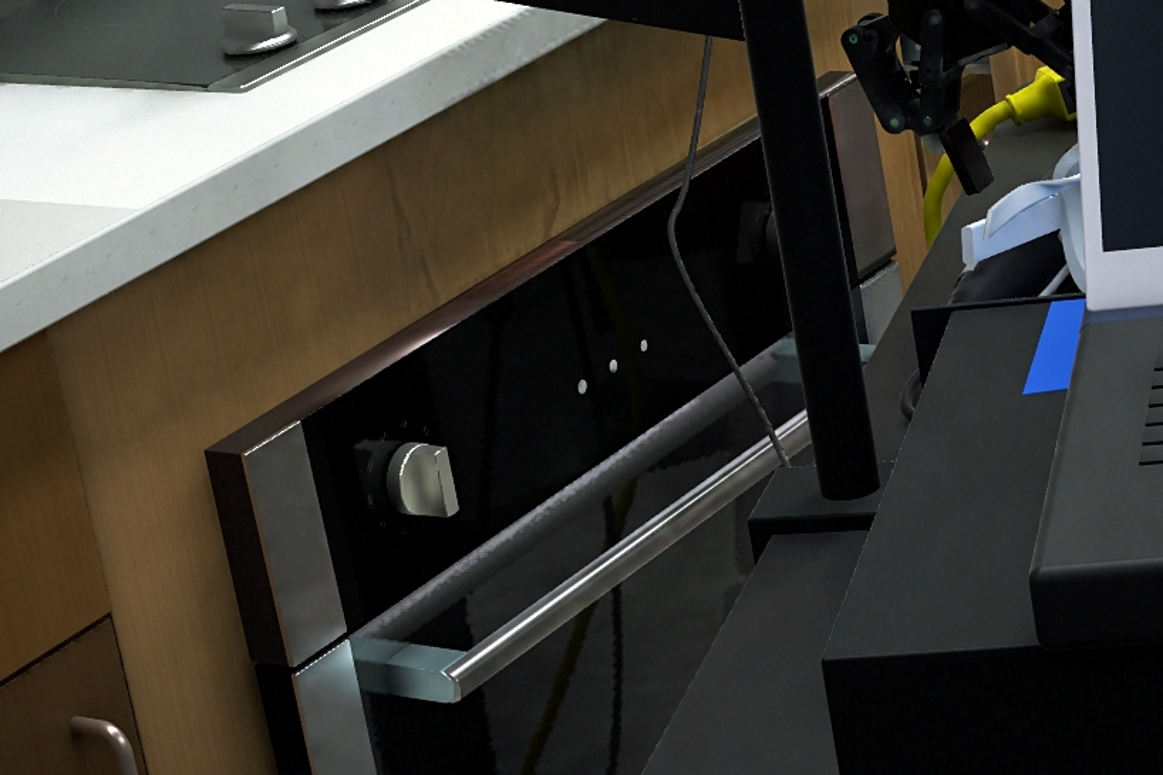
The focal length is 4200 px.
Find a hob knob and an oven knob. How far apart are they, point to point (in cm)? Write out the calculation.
Hob knob: pixel (242, 31), depth ≈ 225.6 cm
Oven knob: pixel (425, 479), depth ≈ 218.2 cm
Difference across the image ≈ 26.0 cm
Depth difference = 225.6 − 218.2 = 7.4 cm
Distance = √(difference across the image² + depth difference²) = √(26.0² + 7.4²) = 27.0 cm
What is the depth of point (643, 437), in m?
2.369
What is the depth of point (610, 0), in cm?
188.7
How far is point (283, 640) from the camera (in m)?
2.130
